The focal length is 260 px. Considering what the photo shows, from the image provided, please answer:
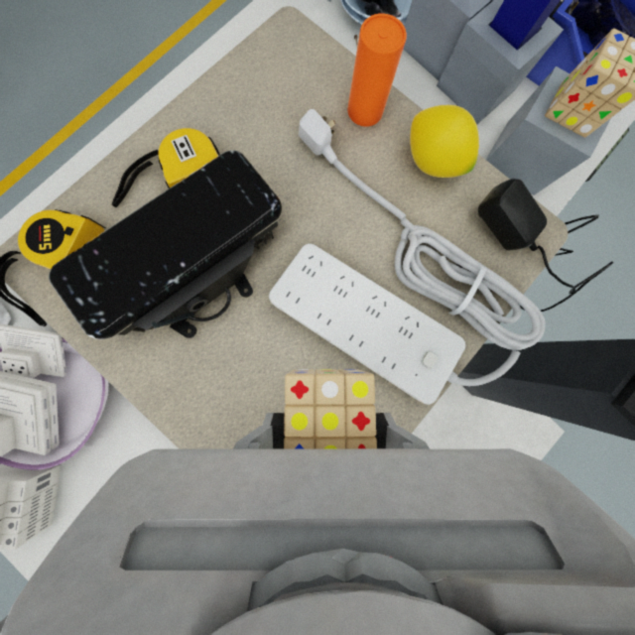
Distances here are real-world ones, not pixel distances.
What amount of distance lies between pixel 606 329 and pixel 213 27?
2290 millimetres

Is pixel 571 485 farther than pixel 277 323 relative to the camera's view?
No

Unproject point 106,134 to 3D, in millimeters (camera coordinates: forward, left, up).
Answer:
(384, 315, 273)

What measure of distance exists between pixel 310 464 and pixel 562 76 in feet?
1.745

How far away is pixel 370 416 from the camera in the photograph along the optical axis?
157mm

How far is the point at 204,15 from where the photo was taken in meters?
1.250

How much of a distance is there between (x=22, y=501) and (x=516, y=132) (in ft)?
2.414

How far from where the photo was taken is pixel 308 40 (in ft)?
1.184

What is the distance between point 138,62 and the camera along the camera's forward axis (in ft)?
3.962

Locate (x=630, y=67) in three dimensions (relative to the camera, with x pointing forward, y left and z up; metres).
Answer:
(0.265, -0.322, 0.257)

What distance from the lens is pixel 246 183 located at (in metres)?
0.266

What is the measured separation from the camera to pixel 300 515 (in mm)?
95

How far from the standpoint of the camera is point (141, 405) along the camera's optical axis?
0.967ft

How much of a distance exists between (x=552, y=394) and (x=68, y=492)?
2.949 ft

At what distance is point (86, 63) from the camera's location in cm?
119.8

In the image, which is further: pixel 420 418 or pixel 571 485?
pixel 420 418

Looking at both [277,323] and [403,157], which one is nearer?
[277,323]
